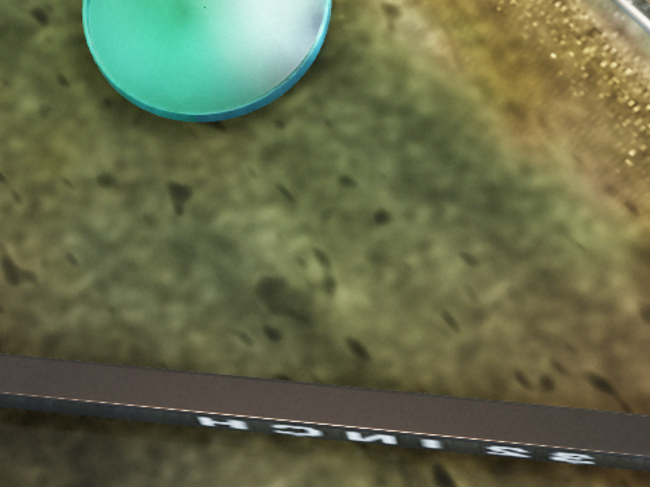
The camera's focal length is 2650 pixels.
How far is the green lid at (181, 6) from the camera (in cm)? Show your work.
Real size: about 8.7 cm
Edge pixels: (82, 6), (330, 6)
Size in the image = 330 - 82 = 248 px
Depth = focal length * real size / size in the image = 2650 * 8.7 / 248 = 93.0 cm
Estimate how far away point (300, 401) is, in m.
0.831
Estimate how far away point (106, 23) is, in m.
0.918
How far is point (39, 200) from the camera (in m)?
0.894
